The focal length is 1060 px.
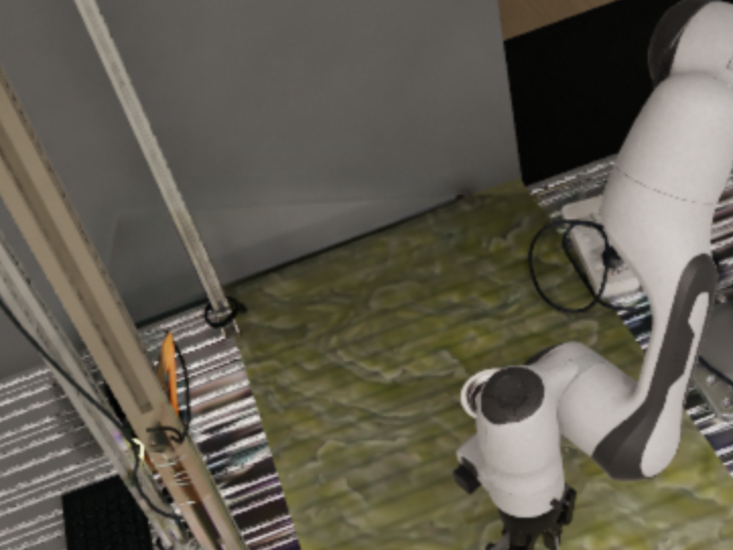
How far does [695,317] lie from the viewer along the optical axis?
107.2cm

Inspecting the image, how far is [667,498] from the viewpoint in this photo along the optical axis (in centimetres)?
147.6

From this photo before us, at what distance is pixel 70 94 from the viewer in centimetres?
161.2

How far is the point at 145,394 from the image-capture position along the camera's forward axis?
2.519ft

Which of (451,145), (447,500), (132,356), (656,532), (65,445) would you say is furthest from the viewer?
(451,145)

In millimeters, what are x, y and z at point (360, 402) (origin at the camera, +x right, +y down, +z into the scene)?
(-10, 206, 1701)

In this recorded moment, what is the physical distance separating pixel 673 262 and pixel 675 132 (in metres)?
0.128

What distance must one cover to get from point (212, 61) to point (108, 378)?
3.298ft

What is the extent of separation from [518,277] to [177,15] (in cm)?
71.1

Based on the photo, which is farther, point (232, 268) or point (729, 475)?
point (232, 268)

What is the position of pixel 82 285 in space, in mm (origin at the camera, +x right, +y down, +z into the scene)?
(-186, 7, 687)

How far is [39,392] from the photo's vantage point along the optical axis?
1.864 metres

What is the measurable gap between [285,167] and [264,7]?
307 millimetres

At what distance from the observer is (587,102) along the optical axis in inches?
86.44

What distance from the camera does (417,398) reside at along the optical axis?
1683 mm

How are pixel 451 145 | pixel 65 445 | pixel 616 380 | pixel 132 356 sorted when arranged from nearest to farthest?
pixel 132 356 < pixel 616 380 < pixel 65 445 < pixel 451 145

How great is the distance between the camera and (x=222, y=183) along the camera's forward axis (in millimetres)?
1809

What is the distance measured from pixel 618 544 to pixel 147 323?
37.66 inches

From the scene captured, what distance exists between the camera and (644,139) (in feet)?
3.454

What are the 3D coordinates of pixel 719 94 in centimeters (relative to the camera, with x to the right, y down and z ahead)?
(34.1, -17.4, 102.8)

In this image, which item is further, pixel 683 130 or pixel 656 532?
pixel 656 532

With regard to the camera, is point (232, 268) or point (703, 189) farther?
point (232, 268)

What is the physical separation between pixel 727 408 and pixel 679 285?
557 mm
